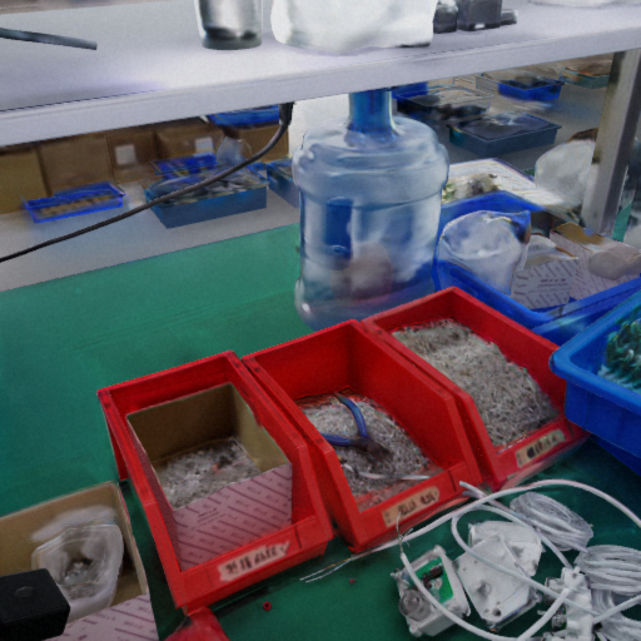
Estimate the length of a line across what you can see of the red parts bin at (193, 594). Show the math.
True size ≈ 16.2 cm
Edge pixels: (140, 505), (300, 437)
Size in pixels = √((300 - 140)² + (505 - 437)²) = 174 px
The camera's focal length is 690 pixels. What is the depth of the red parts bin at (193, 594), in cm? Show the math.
Depth = focal length · true size / size in pixels = 690 · 16.2 / 174 = 64.2 cm
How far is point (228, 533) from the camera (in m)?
0.680
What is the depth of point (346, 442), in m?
0.764
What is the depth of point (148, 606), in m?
0.574
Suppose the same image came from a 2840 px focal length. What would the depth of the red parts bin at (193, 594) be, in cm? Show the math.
Depth = focal length · true size / size in pixels = 2840 · 16.2 / 174 = 264.4 cm
